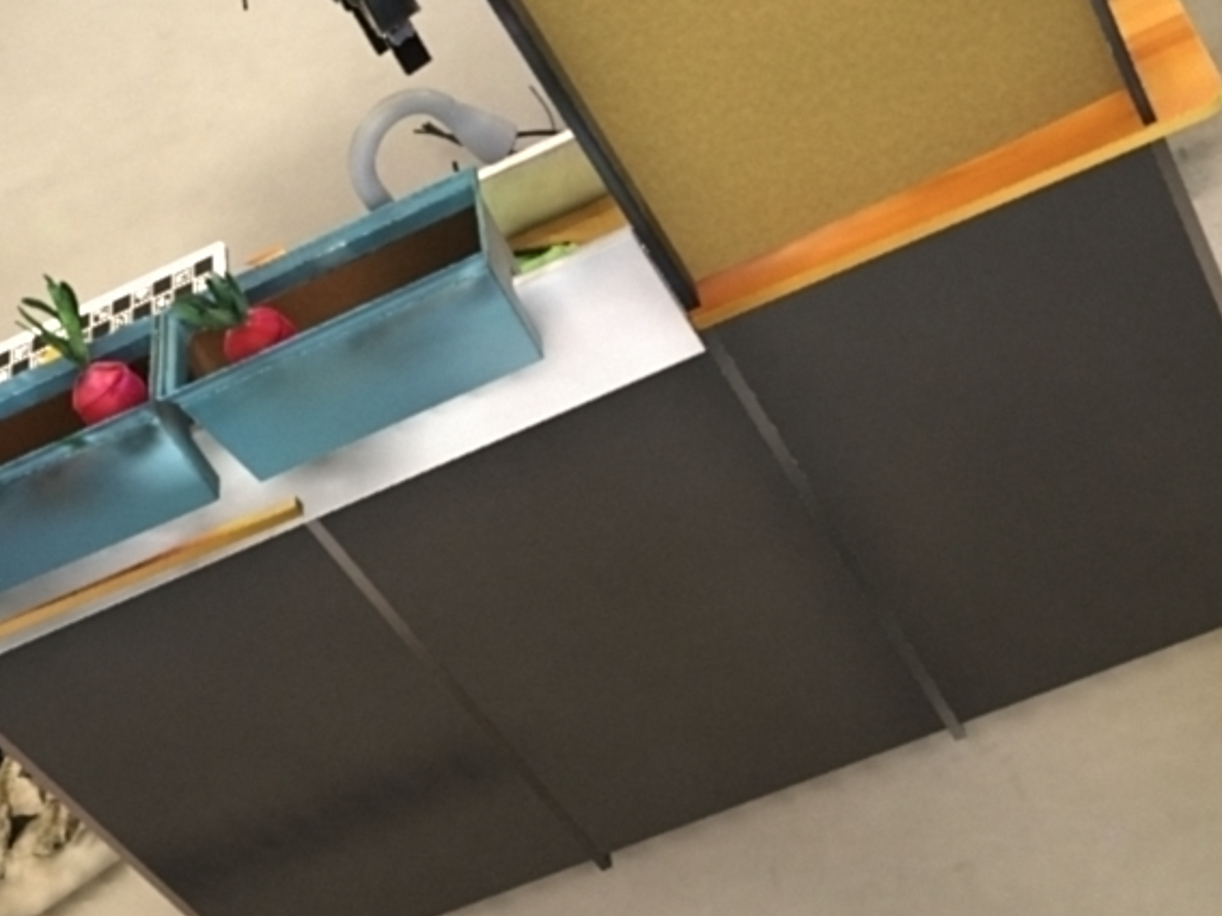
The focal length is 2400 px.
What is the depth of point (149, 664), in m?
1.932
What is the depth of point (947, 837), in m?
2.012
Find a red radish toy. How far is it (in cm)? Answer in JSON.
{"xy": [95, 389], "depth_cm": 172.6}
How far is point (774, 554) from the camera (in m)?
1.893
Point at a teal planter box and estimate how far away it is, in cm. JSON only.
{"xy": [389, 289], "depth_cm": 172.9}
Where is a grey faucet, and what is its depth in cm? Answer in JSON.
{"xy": [473, 130], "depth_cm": 172.2}
